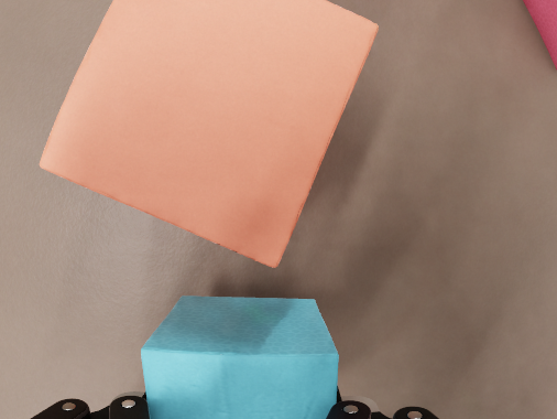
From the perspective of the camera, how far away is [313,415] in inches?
4.47

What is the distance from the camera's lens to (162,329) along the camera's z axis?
129 mm

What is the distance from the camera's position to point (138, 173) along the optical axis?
0.271 ft

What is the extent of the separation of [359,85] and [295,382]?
151 millimetres

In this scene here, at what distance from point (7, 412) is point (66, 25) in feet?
0.825

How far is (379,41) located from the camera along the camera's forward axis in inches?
7.89

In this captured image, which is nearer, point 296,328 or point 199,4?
point 199,4

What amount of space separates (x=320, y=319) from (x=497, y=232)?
134 millimetres

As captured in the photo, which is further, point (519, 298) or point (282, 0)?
point (519, 298)

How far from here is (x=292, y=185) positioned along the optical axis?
0.277 ft

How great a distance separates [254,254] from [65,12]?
0.656 ft

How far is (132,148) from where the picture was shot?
0.082 meters

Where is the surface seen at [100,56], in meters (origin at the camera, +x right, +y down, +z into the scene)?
(-0.040, -0.035, 0.080)

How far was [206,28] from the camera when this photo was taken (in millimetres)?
82

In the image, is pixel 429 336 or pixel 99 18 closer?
pixel 99 18

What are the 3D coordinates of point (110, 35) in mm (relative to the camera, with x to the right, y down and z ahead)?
(-38, -40, 80)

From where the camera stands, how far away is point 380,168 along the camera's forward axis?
0.205 metres
